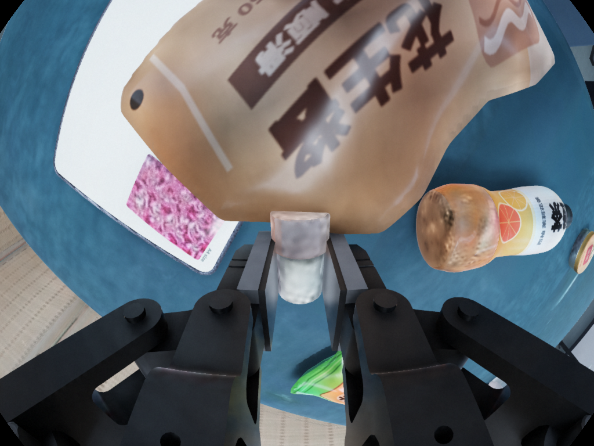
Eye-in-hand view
Q1. How far into the scene is the drink bottle at pixel (x=471, y=220), counting from the camera?
A1. 12.8 cm

Q2. Pixel (x=198, y=224) is less than 50 cm from camera, true? True or false?
A2. true

Q3. does pixel (x=86, y=130) sit closer to the lens than pixel (x=245, y=205) does
True or false?
A3. false

Q4. i need the depth for pixel (x=531, y=200)
A4. 13.4 cm

Q5. Tell me how far into the scene pixel (x=81, y=394) sits, measured from the camera.
A5. 2.3 cm

